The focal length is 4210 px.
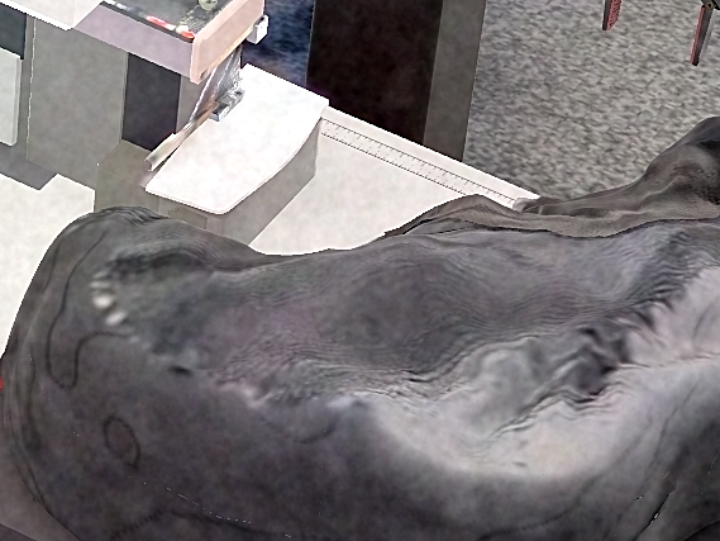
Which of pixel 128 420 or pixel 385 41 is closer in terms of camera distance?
pixel 128 420

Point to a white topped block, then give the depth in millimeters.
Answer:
(208, 162), 4160 millimeters

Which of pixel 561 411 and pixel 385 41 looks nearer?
pixel 561 411

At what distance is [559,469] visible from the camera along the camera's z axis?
3731mm

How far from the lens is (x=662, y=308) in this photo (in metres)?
3.902

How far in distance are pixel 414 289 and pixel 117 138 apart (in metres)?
0.467

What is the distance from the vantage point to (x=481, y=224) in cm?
403.2

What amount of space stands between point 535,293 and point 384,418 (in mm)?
256

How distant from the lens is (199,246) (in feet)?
12.900

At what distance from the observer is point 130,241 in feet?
12.902

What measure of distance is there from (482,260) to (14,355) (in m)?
0.453

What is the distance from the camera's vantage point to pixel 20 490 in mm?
3920

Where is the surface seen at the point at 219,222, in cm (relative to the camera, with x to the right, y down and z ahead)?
(-13.7, -4.7, 411.9)

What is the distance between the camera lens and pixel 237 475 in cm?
375.3

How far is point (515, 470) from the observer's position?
3721mm

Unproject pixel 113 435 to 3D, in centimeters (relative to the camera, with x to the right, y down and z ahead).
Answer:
(-22.3, 14.9, 380.4)

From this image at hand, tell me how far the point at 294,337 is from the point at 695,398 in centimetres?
37.6

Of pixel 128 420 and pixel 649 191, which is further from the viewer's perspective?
pixel 649 191
